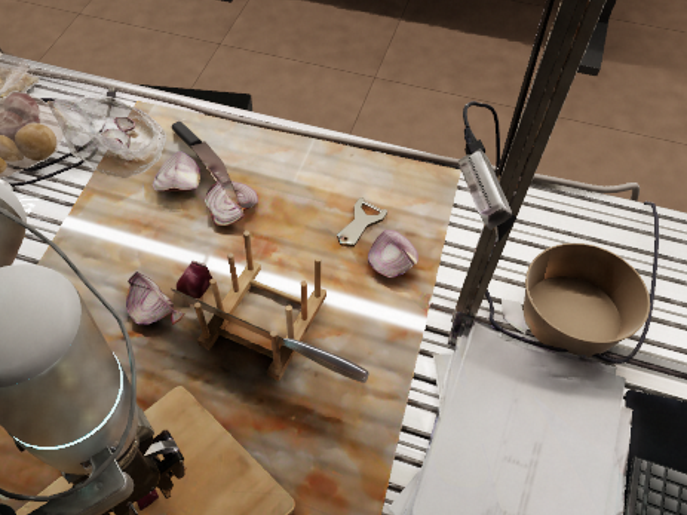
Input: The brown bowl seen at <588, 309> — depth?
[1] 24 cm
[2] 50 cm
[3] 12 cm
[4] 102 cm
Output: [4]
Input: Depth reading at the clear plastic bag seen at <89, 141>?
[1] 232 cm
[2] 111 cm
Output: [2]
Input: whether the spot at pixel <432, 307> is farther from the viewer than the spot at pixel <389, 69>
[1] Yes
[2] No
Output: [2]
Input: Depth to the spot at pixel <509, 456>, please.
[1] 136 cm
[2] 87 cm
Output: [2]
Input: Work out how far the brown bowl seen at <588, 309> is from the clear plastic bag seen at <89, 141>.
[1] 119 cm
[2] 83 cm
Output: [2]
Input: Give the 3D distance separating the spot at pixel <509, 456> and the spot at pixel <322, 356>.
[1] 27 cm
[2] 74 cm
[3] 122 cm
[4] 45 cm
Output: [1]
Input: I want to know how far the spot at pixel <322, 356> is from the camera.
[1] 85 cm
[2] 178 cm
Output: [1]
